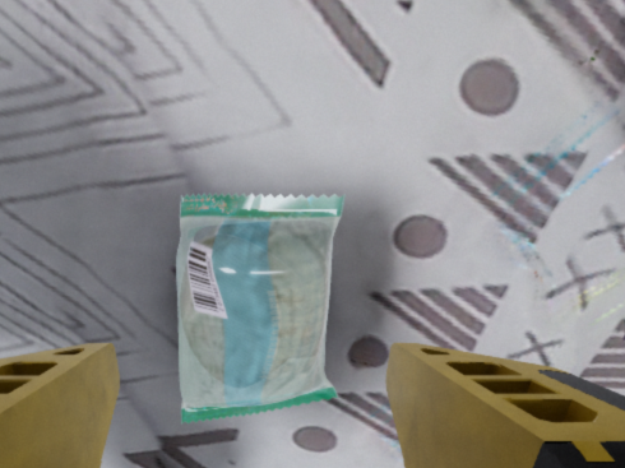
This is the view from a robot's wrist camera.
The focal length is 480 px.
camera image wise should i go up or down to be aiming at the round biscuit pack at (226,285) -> Up, toward the round biscuit pack at (226,285).
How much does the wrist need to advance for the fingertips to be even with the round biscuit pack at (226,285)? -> 13 mm.
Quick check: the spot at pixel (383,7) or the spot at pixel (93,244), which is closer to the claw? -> Looks like the spot at pixel (93,244).
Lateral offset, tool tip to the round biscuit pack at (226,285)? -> For the round biscuit pack at (226,285): 7 mm left.
